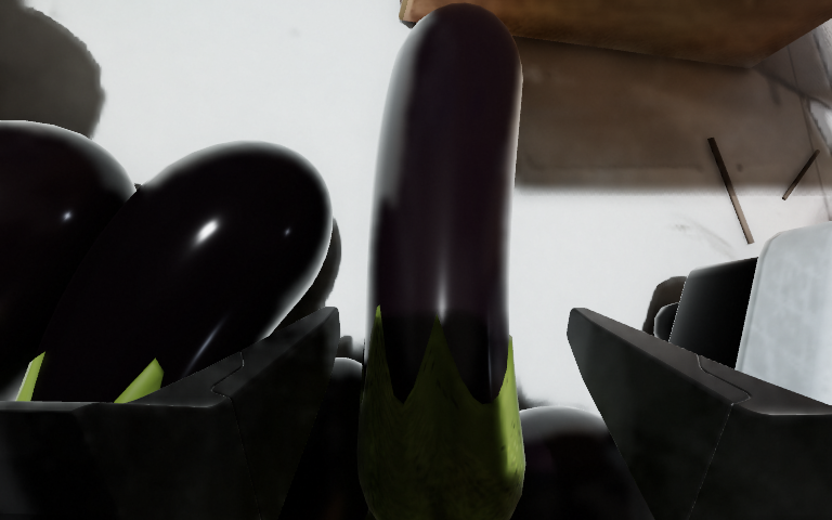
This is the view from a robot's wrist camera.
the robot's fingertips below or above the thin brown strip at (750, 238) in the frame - below
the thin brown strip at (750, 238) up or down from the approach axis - down
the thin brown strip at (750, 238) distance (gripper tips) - 0.255 meters
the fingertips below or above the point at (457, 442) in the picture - above
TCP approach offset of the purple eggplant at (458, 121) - 0.036 meters
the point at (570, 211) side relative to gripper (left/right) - right
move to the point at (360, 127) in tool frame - left: 0.044 meters, up: 0.058 meters, forward: 0.098 meters
